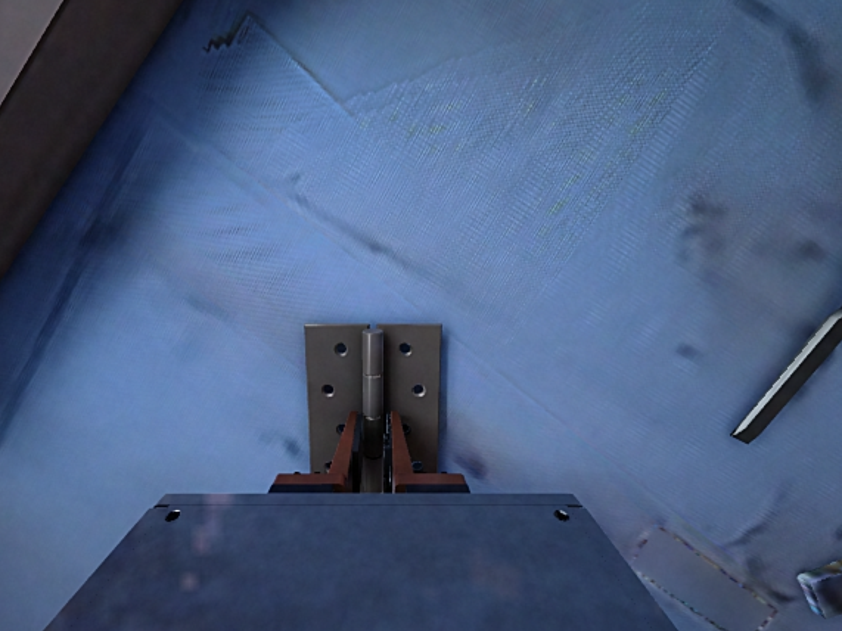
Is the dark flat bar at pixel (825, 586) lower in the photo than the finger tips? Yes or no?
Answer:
Yes
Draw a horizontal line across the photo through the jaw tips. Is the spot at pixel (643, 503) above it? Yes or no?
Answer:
No
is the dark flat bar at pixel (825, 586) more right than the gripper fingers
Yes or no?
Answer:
Yes
